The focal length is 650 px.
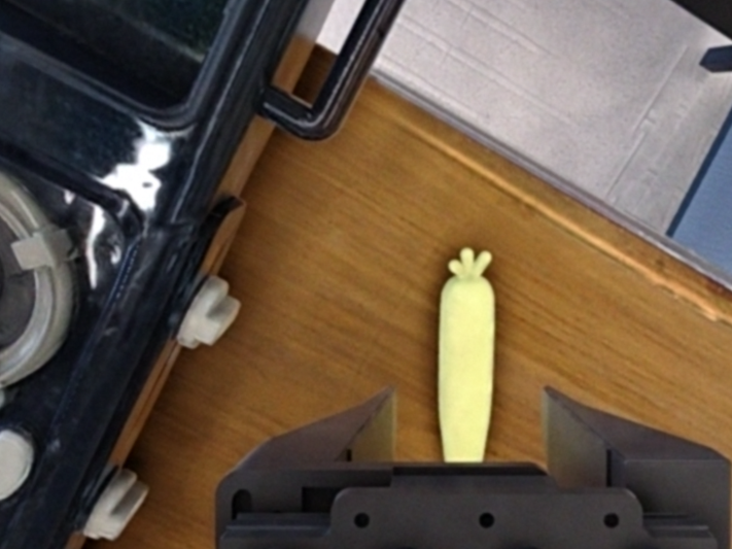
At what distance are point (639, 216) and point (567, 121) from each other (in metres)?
0.174

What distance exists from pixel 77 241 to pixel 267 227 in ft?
0.213

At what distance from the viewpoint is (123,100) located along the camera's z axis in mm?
201

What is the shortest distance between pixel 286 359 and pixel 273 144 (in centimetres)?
8.5

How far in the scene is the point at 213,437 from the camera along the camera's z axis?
283 mm

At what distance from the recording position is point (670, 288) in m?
0.244

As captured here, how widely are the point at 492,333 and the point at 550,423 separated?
6.9 centimetres

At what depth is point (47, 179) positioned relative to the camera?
8.51 inches

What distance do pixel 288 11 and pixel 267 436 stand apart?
16.9 cm

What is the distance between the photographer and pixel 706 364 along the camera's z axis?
0.251m

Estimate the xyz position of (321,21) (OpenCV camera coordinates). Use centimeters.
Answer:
(-1.4, -8.5, 22.6)

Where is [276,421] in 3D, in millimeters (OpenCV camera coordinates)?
(-36, 61, 278)

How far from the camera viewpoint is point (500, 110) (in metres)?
0.882

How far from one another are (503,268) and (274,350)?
0.321ft

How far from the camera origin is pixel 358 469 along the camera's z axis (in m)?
0.117

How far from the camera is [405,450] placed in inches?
10.86

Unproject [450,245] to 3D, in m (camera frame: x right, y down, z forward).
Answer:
(0.033, -0.011, 0.249)

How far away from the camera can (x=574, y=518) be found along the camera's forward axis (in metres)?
0.101
